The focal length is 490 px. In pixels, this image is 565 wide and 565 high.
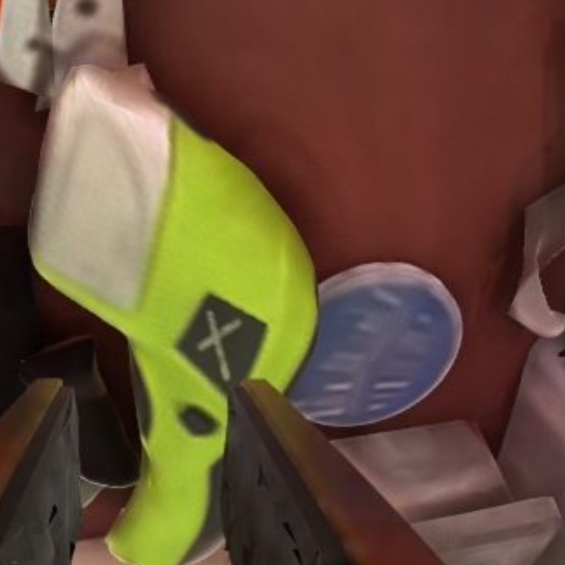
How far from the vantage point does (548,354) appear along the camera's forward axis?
0.605ft

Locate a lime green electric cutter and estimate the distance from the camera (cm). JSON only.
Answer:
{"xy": [100, 210], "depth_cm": 9.1}

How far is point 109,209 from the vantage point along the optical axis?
92 mm

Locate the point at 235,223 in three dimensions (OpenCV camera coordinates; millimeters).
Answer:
(-10, -13, 111)

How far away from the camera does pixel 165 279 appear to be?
0.102 meters

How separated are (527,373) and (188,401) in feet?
0.497

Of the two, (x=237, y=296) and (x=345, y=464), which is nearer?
(x=345, y=464)

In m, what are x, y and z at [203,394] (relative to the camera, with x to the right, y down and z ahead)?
(-0.021, 0.030, 0.126)

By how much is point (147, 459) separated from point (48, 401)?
113mm

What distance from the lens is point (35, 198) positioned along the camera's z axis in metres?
0.089

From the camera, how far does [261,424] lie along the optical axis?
5.7cm

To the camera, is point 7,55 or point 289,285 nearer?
point 7,55

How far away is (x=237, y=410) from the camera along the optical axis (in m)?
0.065

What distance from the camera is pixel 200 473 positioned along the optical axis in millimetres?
146

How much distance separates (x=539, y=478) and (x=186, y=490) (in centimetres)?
15.4

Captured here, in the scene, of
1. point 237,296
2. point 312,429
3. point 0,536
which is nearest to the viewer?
point 0,536

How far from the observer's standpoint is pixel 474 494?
0.179 meters

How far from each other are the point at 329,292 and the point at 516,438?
5.25 inches
